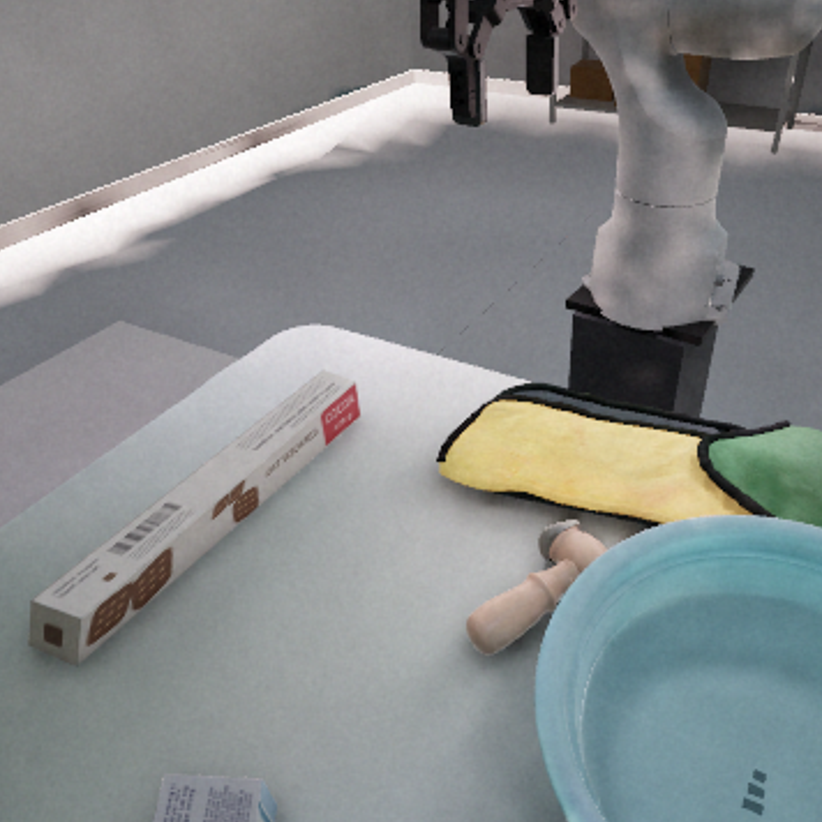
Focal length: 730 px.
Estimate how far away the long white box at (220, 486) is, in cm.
55.3
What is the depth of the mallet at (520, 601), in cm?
53.0
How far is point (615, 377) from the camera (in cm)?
89.2
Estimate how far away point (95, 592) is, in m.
0.48
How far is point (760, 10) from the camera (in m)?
0.63
